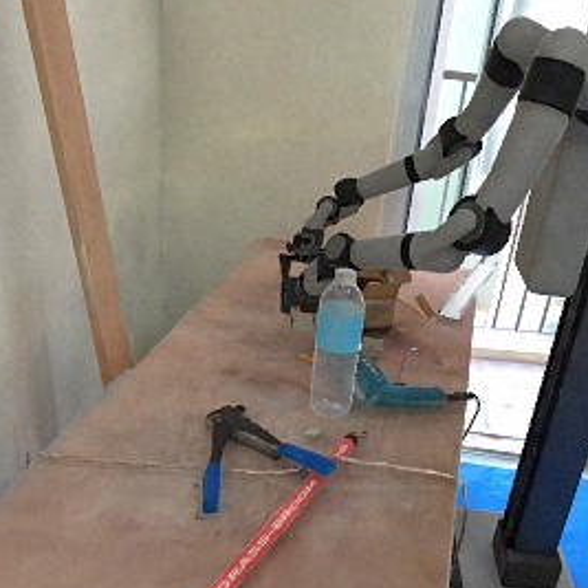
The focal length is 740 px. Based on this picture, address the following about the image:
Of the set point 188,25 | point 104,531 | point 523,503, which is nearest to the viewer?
point 104,531

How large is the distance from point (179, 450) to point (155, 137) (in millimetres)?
1228

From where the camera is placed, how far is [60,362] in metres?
1.64

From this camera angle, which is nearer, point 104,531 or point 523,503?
point 104,531

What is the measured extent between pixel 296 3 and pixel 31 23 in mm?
1020

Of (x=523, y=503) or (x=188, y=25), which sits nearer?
(x=523, y=503)

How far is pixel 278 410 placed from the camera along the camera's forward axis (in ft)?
4.16

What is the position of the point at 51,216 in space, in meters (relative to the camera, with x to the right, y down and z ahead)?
(-0.475, -0.143, 1.536)

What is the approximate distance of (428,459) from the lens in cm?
116.4

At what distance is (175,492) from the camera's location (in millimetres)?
1036

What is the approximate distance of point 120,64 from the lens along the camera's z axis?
1830mm

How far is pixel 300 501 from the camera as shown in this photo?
1003mm

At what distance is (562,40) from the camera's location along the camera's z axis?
1073mm

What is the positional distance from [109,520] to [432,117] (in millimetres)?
1672

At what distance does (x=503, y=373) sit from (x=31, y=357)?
221.4cm

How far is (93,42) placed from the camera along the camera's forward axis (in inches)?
65.59

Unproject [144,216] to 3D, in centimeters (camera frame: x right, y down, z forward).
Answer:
(-40.7, -20.1, 212.3)

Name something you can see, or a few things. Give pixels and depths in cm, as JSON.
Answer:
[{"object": "clear water bottle", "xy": [342, 364], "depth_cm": 121.4}, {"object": "teal power drill", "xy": [417, 397], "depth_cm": 128.3}, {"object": "blue handled rivet pliers", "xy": [267, 443], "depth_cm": 112.5}, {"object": "long silver metal channel", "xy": [454, 300], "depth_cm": 181.6}]
